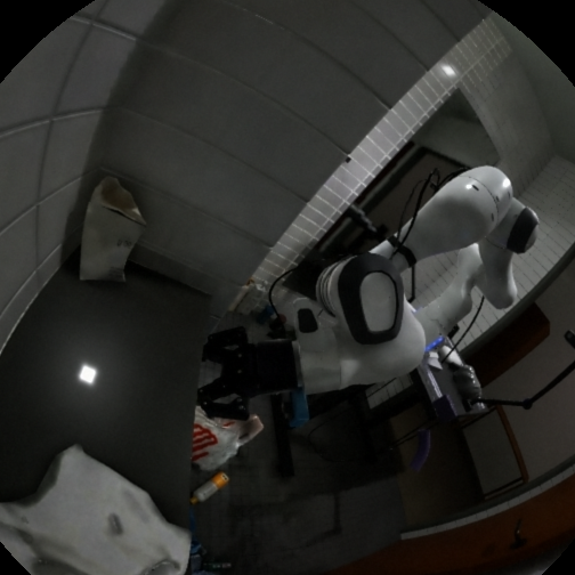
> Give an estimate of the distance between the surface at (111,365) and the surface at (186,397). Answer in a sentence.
The Euclidean distance from the surface at (111,365) to the surface at (186,397) measures 84mm.
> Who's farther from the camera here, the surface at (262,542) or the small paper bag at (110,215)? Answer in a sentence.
Measured from the camera, the farther of the surface at (262,542) and the small paper bag at (110,215) is the surface at (262,542).
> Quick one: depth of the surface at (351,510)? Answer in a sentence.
The camera sees the surface at (351,510) at a depth of 1055mm.
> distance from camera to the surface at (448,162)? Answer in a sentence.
The surface at (448,162) appears at a camera distance of 1224mm.
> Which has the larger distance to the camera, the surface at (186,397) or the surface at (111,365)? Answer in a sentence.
Checking the surface at (186,397) against the surface at (111,365), the farther from the camera turns out to be the surface at (186,397).
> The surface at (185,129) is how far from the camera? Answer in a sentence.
From the viewpoint of this photo, the surface at (185,129) is 213mm away.
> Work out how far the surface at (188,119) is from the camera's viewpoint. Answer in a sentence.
From the viewpoint of this photo, the surface at (188,119) is 206mm away.
